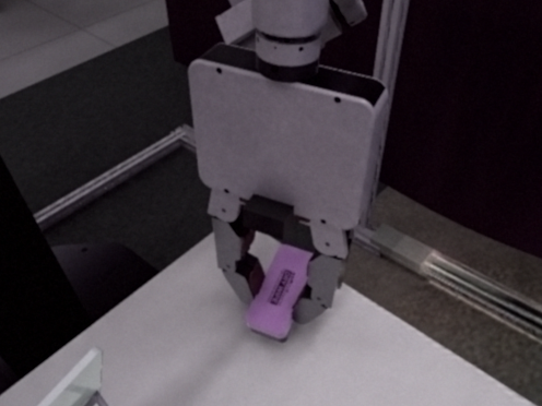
Relative to the whiteboard eraser @ (277, 293), pixel (389, 94) is further back by 62.7 centimeters.
Relative to pixel (400, 26), pixel (338, 59) is further back by 46.9 centimeters.
Relative to pixel (380, 43), pixel (376, 206) is further back by 51.6 centimeters.
Relative to pixel (184, 368), pixel (445, 72) is further back by 75.0 centimeters.
